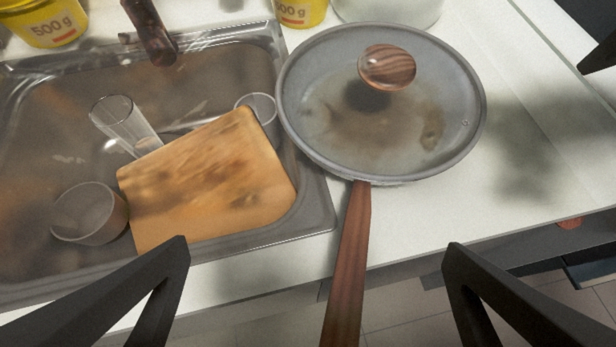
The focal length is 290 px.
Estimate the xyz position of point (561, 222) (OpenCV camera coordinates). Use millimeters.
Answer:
(354, 69, 399)

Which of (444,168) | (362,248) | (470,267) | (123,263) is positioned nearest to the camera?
(470,267)

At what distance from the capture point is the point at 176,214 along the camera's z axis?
0.463 metres

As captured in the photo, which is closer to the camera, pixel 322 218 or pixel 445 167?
pixel 445 167

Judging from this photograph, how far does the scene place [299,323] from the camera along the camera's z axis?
41.32 inches

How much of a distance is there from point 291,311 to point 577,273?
84.6 centimetres

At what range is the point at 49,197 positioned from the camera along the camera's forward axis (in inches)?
17.34

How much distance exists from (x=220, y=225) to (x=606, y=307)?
4.778ft

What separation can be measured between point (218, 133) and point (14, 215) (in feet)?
0.943

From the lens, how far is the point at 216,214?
44.1 cm

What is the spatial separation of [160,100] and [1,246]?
31.3 centimetres

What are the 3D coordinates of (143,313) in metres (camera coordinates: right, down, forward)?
(-0.054, 0.046, 0.094)

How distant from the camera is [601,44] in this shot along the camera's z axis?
0.205 meters

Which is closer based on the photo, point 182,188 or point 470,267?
point 470,267

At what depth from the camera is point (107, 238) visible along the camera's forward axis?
1.507 feet

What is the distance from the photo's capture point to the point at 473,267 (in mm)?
90

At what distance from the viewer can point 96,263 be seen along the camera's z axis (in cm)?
47.3
